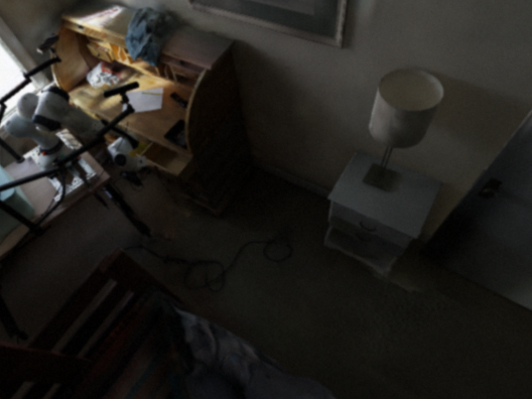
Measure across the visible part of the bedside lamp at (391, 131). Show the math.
Real size ≈ 64.0 cm
Edge pixels: (367, 183), (420, 70)
Size in the image = √((420 − 367)² + (183 − 70)²) = 125 px
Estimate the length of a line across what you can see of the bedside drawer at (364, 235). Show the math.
Real size ≈ 45.1 cm
Edge pixels: (329, 218), (401, 253)
Size in the image = √((401 − 329)² + (253 − 218)²) = 80 px
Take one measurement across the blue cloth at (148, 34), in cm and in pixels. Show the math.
Real size ≈ 26.9 cm
Edge pixels: (140, 56), (157, 12)
Size in the image = √((157 − 140)² + (56 − 12)²) = 47 px
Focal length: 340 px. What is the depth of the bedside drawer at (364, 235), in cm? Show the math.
Distance = focal length × real size ÷ size in the image = 340 × 45.1 ÷ 80 = 191.7 cm
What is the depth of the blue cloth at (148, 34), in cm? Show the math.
Distance = focal length × real size ÷ size in the image = 340 × 26.9 ÷ 47 = 194.6 cm
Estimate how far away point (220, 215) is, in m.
2.723
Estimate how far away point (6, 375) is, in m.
1.304
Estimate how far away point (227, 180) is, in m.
2.595
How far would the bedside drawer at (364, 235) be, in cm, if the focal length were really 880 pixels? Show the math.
Distance = focal length × real size ÷ size in the image = 880 × 45.1 ÷ 80 = 496.1 cm
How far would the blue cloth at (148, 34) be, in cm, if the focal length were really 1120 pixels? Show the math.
Distance = focal length × real size ÷ size in the image = 1120 × 26.9 ÷ 47 = 641.0 cm
